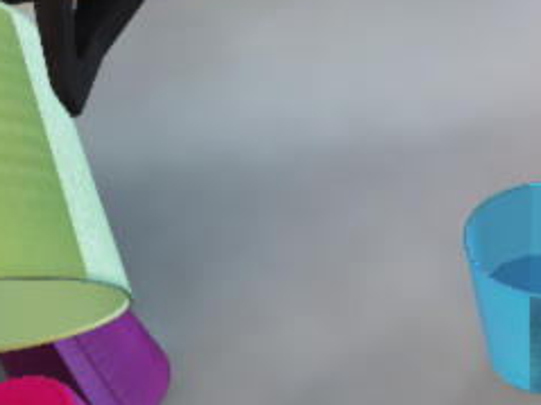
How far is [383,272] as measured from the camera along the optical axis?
41.9 cm

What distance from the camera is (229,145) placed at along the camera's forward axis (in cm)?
56.2

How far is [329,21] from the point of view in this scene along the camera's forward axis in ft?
2.287

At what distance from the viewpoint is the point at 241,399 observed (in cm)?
36.9

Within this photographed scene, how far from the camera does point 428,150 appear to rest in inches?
19.92

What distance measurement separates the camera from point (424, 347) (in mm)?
368

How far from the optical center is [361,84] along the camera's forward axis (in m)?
0.595
